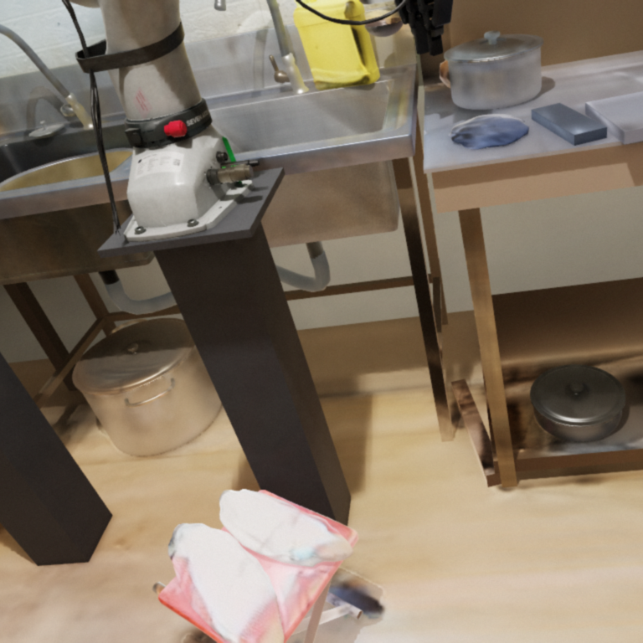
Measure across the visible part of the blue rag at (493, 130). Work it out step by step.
Actual size ≈ 12.4 cm
Edge pixels: (449, 137), (527, 125)
Size in pixels = √((527 - 449)² + (137 - 125)²) = 79 px
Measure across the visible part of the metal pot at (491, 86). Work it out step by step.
Actual size ≈ 16.1 cm
Edge pixels: (450, 85), (540, 73)
Size in pixels = √((540 - 450)² + (85 - 73)²) = 91 px
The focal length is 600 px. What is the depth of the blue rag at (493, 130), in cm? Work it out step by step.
Depth = focal length · actual size / size in pixels = 600 · 12.4 / 79 = 94.2 cm
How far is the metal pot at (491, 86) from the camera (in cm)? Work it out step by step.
Depth = focal length · actual size / size in pixels = 600 · 16.1 / 91 = 106.2 cm
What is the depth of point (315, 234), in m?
1.256
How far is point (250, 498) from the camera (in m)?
1.132
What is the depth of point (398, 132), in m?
1.065
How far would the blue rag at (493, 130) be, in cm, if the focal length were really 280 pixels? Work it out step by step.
Depth = focal length · actual size / size in pixels = 280 · 12.4 / 79 = 43.9 cm
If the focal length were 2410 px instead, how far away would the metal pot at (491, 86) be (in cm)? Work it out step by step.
Depth = focal length · actual size / size in pixels = 2410 · 16.1 / 91 = 426.4 cm
